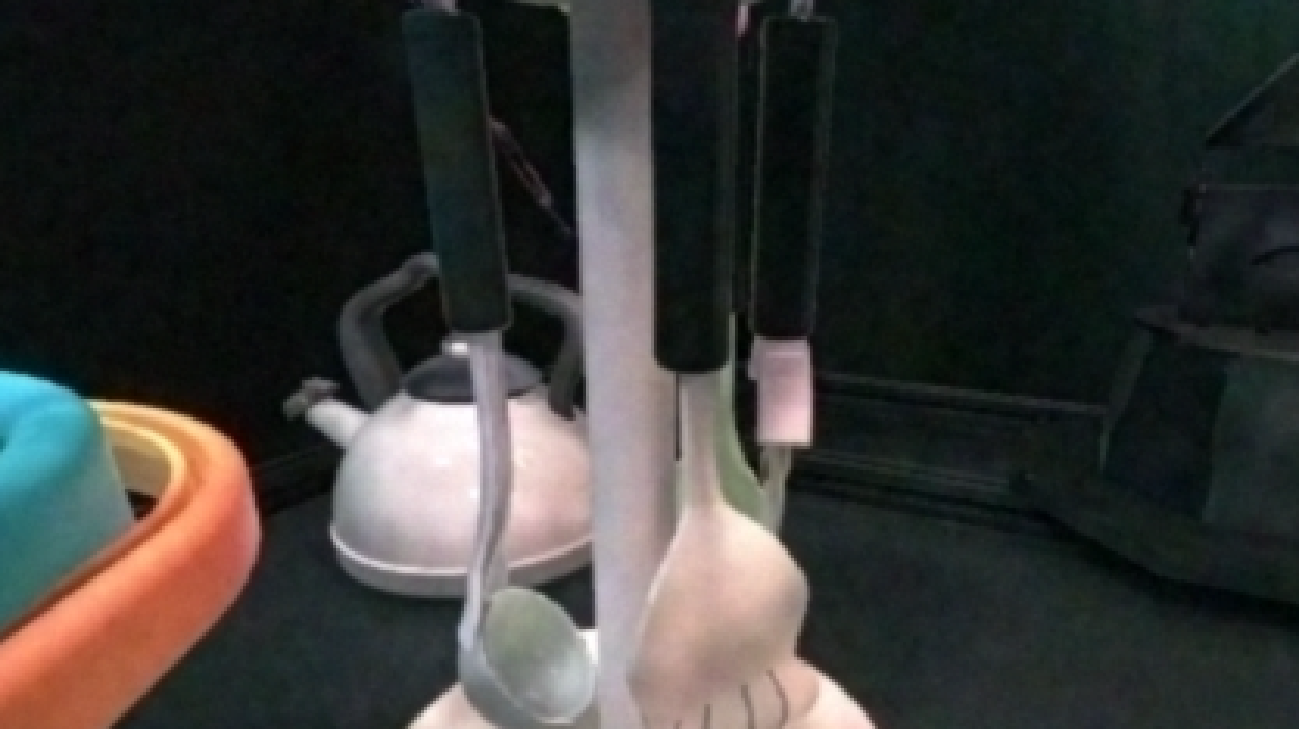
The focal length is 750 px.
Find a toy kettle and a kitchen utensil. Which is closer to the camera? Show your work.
Toy kettle: at (425, 459), depth ~ 28.5 cm
Kitchen utensil: at (792, 197), depth ~ 14.5 cm
Compare the depths: 14.5 < 28.5
Closer: kitchen utensil
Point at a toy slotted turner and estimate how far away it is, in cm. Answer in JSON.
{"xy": [724, 593], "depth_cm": 14.3}
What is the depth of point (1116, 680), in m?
0.253
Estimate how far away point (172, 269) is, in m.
0.326
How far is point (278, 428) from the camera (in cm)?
38.6
